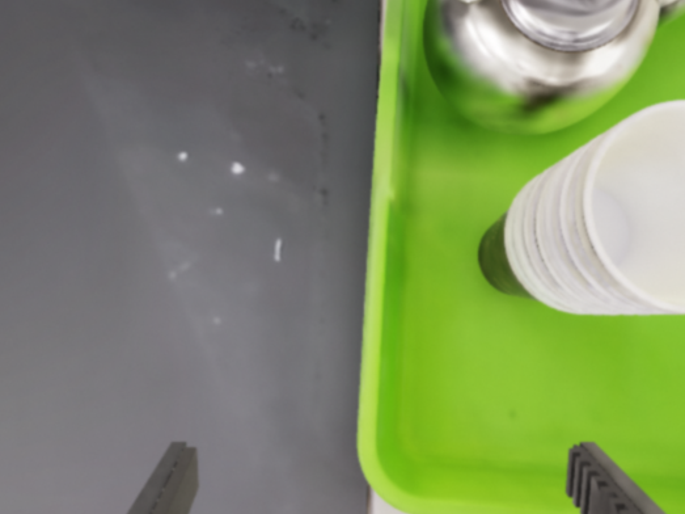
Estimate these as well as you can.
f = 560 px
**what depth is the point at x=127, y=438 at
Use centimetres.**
34.7 cm

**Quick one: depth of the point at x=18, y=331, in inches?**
13.9 in

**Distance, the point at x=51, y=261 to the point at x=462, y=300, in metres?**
0.266 m

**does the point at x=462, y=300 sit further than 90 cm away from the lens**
no

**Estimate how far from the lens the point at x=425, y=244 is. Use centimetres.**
35.7 cm

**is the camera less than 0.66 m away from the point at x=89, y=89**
yes

